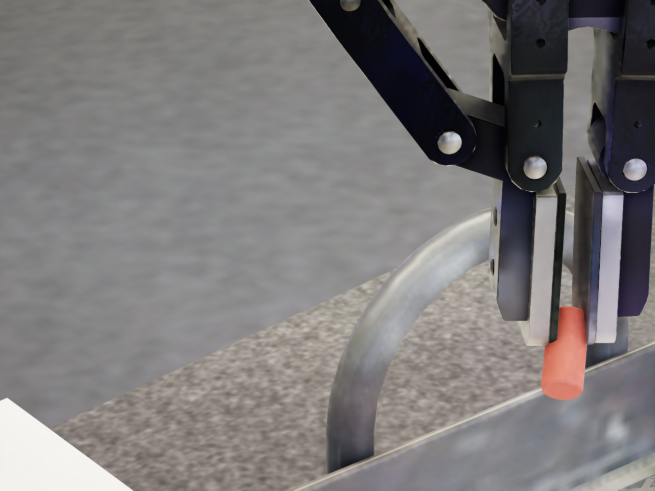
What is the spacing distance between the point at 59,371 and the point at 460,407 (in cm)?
37.2

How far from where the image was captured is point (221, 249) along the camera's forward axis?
2.57 meters

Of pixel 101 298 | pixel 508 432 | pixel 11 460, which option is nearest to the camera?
pixel 11 460

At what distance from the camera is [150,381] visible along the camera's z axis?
2.35 metres

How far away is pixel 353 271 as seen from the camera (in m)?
2.53

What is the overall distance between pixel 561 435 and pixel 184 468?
3.968 ft

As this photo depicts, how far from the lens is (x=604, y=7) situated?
53.8 cm

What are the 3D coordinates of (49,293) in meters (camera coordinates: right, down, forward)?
(-0.269, 0.046, 2.491)

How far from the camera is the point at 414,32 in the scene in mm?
554

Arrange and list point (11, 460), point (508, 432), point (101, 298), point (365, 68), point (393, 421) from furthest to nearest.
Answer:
point (101, 298), point (393, 421), point (508, 432), point (11, 460), point (365, 68)

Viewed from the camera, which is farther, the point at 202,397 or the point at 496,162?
the point at 202,397

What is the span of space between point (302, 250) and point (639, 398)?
1.51 m

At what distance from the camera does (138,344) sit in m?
2.41

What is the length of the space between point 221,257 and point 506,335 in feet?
1.02

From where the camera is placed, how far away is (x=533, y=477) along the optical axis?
3.421ft

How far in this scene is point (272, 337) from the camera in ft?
7.94

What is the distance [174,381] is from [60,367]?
109 mm

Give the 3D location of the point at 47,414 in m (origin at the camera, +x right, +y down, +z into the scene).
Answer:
(-0.250, 0.151, 2.303)

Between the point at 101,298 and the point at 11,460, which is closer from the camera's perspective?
the point at 11,460

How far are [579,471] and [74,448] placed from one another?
231mm

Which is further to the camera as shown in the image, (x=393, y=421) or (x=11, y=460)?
(x=393, y=421)

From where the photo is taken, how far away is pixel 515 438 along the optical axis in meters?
1.03

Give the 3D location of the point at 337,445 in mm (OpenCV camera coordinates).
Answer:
(4, 77, 985)
